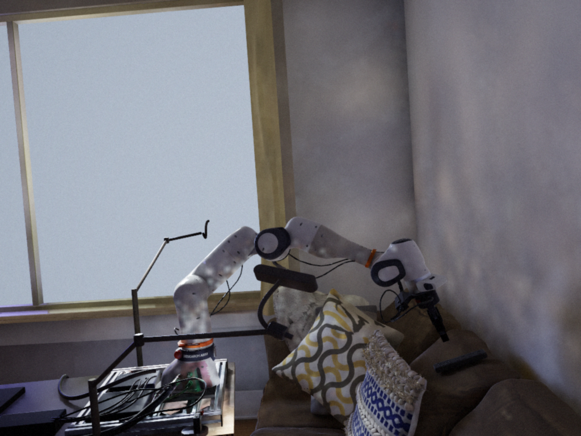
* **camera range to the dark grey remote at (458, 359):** 1.51m
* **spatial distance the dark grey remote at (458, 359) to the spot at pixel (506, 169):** 0.68m
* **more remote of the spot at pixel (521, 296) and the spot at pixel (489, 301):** the spot at pixel (489, 301)
